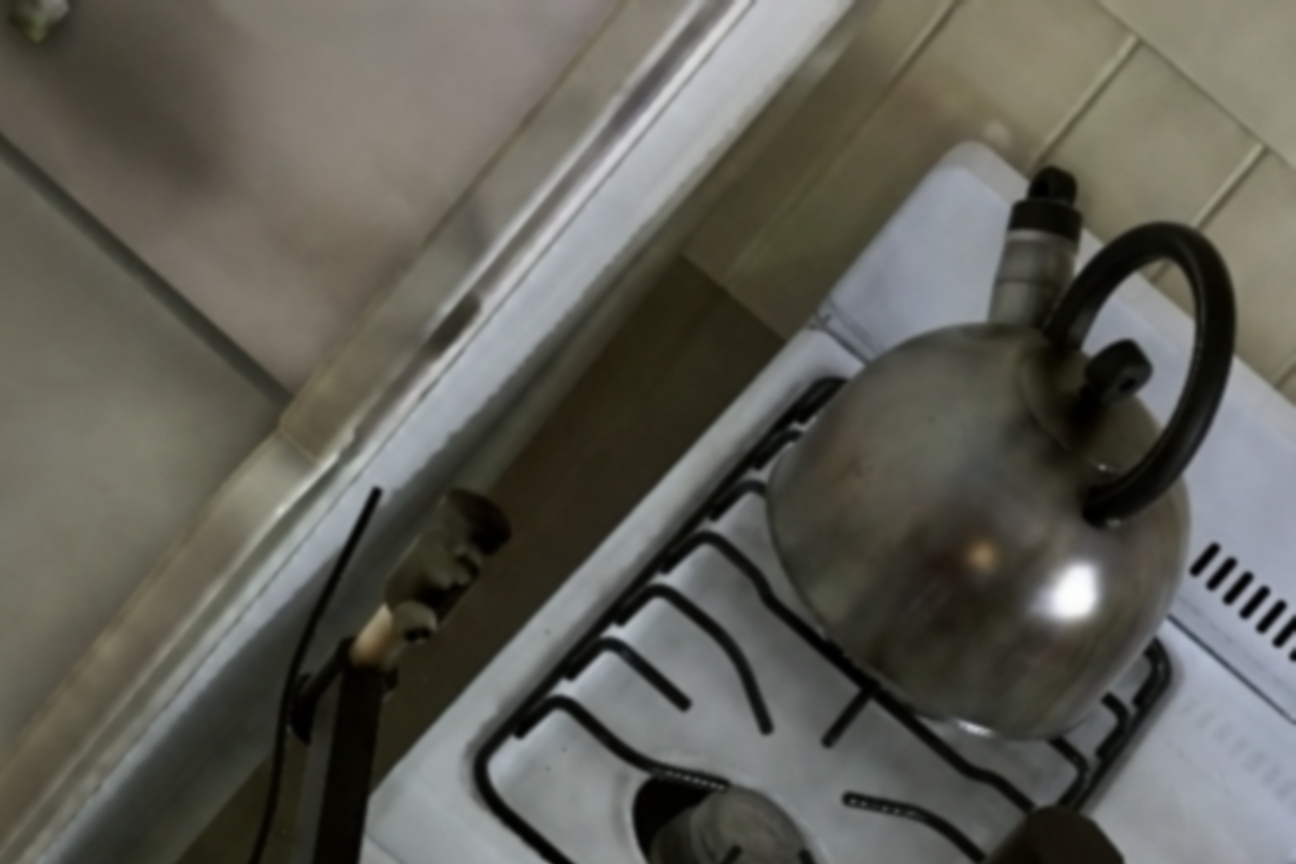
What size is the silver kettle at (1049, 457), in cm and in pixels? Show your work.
Physical size: about 24.9 cm
Edges: (861, 668), (1225, 263)
Size in pixels = sqrt((1225 - 861)^2 + (668 - 263)^2) = 545 px
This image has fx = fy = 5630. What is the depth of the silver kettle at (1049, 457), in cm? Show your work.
Depth = focal length * physical size / size in pixels = 5630 * 24.9 / 545 = 257.2 cm
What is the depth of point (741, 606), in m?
2.667
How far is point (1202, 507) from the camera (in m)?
2.791
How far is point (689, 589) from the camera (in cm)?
265.2
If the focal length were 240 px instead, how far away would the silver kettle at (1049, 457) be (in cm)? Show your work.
Depth = focal length * physical size / size in pixels = 240 * 24.9 / 545 = 11.0 cm
